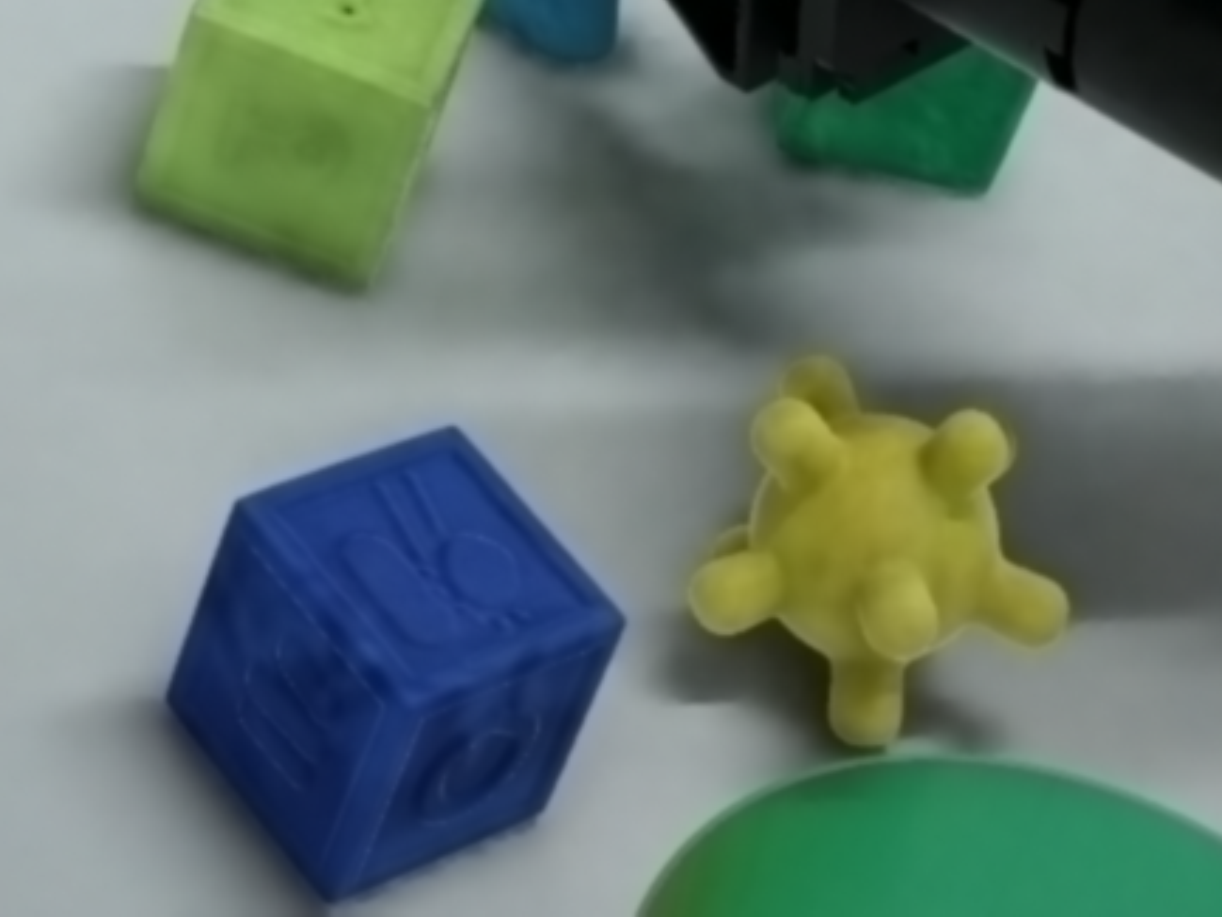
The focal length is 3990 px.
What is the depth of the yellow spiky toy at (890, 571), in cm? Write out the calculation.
True size ≈ 6.8 cm
Endpoints: (830, 724), (952, 414)
Size in pixels = √((952 - 830)² + (724 - 414)²) = 333 px
Distance = focal length · true size / size in pixels = 3990 · 6.8 / 333 = 81.5 cm
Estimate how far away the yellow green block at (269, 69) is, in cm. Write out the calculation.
True size ≈ 5.8 cm
Endpoints: (181, 35), (434, 134)
Size in pixels = √((434 - 181)² + (134 - 35)²) = 272 px
Distance = focal length · true size / size in pixels = 3990 · 5.8 / 272 = 85.1 cm
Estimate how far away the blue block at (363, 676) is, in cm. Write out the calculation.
True size ≈ 7.4 cm
Endpoints: (230, 784), (547, 530)
Size in pixels = √((547 - 230)² + (784 - 530)²) = 406 px
Distance = focal length · true size / size in pixels = 3990 · 7.4 / 406 = 72.7 cm
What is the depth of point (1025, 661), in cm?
82.7
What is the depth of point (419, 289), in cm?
85.8
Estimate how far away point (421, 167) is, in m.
0.89
